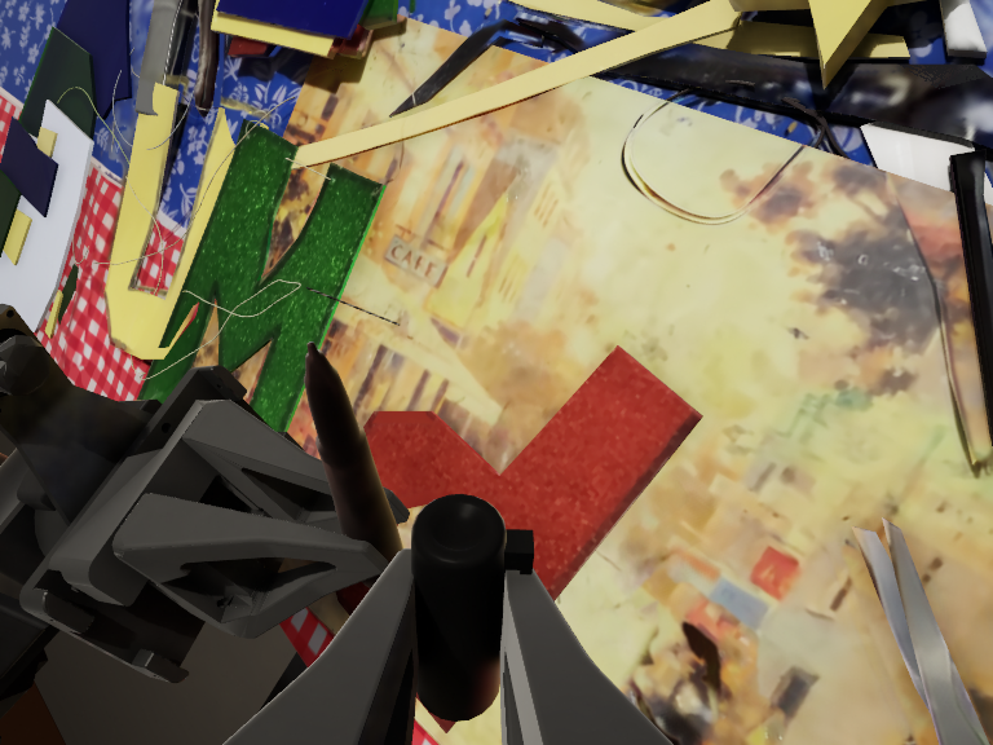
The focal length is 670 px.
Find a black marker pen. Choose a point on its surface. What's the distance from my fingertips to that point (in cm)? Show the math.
Where the fingertips would meet: pixel (461, 578), depth: about 10.9 cm
Black marker pen: pixel (332, 411), depth: about 15.7 cm
Ahead = object depth - fingertip depth = 15.7 - 10.9 = 4.8 cm
Right of the fingertips: about -3.3 cm
Down from the fingertips: about -2.4 cm
Straight-line distance = sqrt(ahead^2 + right^2 + down^2) = sqrt(4.8^2 + (-3.3)^2 + (-2.4)^2) = 6.3 cm
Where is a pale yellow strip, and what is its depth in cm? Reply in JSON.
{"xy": [722, 20], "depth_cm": 27.8}
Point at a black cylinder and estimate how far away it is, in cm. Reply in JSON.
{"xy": [466, 536], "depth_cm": 9.2}
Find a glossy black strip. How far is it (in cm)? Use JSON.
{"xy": [879, 96], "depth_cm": 24.9}
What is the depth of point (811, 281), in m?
0.26
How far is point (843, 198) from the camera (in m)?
0.25
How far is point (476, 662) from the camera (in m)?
0.10
